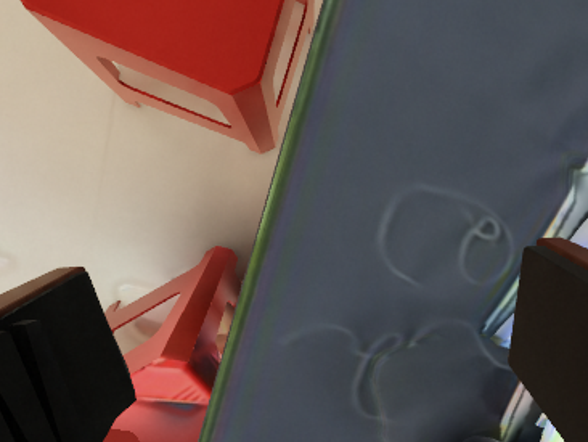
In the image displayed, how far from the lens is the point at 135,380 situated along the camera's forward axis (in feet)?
1.632

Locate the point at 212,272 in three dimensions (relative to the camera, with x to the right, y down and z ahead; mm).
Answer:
(-154, 125, 774)

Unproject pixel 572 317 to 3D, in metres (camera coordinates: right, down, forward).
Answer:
(0.039, 0.014, 0.040)

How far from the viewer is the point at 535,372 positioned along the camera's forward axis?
48mm

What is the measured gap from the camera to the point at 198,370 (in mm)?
510

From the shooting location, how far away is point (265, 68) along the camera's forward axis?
1.509 ft

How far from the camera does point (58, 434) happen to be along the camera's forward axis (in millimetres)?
52

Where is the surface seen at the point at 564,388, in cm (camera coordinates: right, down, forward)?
(4.0, 2.5, 4.1)

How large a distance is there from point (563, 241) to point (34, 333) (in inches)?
3.08

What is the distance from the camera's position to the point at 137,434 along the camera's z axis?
509 mm

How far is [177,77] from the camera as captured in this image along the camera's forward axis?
18.66 inches

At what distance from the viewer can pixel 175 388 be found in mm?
503

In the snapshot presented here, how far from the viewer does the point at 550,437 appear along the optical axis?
0.621 feet

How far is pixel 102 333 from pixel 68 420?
1.4 centimetres
